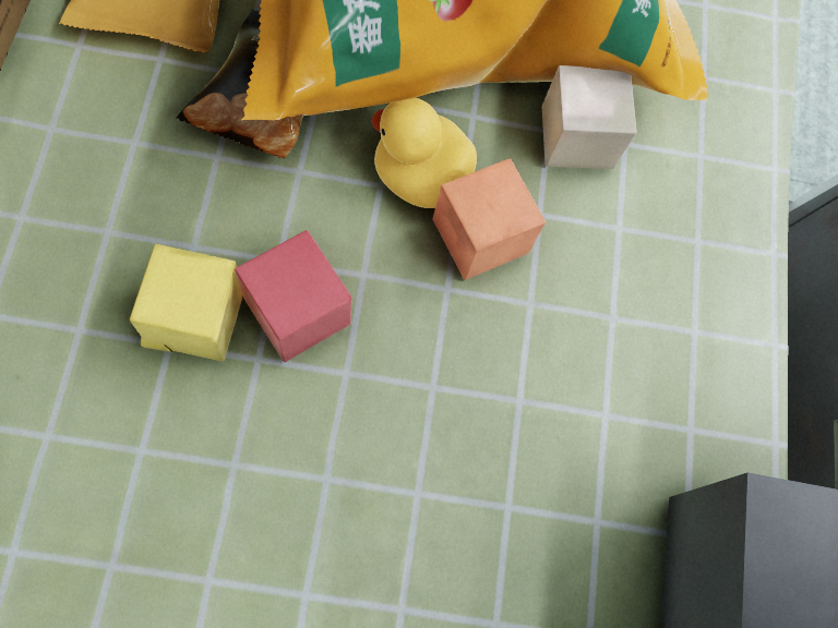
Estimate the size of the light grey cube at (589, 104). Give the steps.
True size: about 4.8 cm
Opposite edges: (589, 67), (589, 167)
Size in pixels = 167 - 67 = 100 px
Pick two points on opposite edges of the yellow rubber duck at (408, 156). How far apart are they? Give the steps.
True size: about 4.4 cm
Opposite edges: (382, 180), (449, 119)
Size in pixels = sqrt((449 - 382)^2 + (180 - 119)^2) = 91 px
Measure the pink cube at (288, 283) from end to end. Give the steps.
True size: about 4.8 cm
Opposite edges: (269, 249), (322, 340)
Size in pixels = sqrt((322 - 269)^2 + (340 - 249)^2) = 105 px
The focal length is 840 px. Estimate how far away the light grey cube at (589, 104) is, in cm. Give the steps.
Depth = focal length * true size / size in pixels = 840 * 4.8 / 100 = 40.3 cm
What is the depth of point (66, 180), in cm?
38.9
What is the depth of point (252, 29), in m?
0.419
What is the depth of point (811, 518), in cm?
29.4
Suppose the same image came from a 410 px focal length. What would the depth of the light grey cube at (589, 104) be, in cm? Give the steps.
Depth = focal length * true size / size in pixels = 410 * 4.8 / 100 = 19.7 cm
